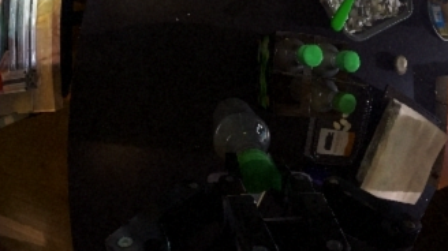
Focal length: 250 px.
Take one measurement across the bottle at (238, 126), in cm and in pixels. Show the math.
Physical size ~ 4.5 cm
Opposite edges: (213, 132), (264, 122)
Size in pixels = sqrt((264 - 213)**2 + (132 - 122)**2) = 52 px
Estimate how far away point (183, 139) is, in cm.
45.0
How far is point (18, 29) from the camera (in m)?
0.282
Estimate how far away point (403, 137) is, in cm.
36.1
